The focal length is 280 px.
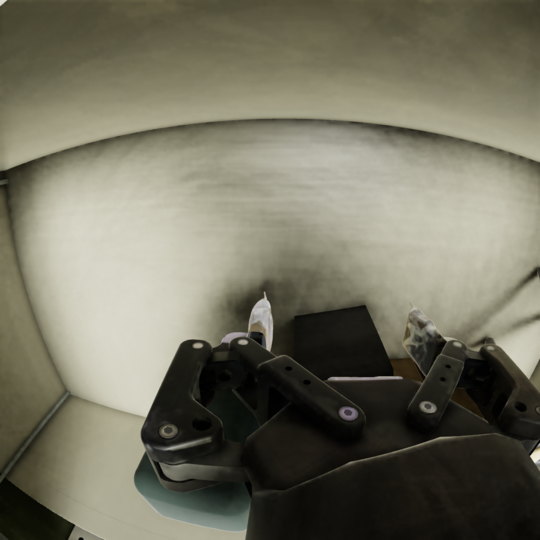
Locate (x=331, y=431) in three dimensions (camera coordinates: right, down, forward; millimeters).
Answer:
(17, 45, 67)

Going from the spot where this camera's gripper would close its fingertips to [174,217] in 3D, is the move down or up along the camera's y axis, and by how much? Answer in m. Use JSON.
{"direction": "up", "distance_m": 0.060}

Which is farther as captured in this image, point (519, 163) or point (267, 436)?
point (519, 163)

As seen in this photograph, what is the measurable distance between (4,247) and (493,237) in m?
0.491

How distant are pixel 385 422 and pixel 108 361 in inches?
11.76

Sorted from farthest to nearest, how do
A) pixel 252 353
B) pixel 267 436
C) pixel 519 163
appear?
pixel 519 163
pixel 252 353
pixel 267 436

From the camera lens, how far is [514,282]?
0.626ft

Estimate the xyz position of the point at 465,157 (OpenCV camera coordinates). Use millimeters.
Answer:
(149, -86, 162)

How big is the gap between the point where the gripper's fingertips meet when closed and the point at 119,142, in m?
0.204

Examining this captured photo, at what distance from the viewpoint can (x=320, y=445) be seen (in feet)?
0.209

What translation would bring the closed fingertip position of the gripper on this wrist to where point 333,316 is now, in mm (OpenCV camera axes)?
(5, 17, 26)

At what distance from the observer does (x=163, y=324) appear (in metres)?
0.237

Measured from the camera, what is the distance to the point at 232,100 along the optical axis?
0.119 m

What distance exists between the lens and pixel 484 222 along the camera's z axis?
0.582ft

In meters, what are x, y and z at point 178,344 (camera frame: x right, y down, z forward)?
(-0.086, 0.070, 0.244)

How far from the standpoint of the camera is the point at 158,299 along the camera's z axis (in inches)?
8.98

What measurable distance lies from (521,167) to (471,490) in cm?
25.6

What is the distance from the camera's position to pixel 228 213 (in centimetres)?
19.7

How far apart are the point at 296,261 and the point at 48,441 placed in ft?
1.224

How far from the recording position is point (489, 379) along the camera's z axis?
102 millimetres

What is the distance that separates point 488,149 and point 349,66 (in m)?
0.173

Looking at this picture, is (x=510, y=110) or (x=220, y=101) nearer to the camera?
(x=510, y=110)

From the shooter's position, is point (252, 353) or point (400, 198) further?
point (400, 198)

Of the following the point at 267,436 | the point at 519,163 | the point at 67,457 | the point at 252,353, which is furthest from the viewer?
the point at 67,457

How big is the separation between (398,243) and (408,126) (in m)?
0.086

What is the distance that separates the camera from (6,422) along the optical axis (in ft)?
0.600

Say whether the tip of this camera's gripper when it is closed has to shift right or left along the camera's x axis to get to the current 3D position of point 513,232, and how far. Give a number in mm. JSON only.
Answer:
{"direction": "right", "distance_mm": 170}
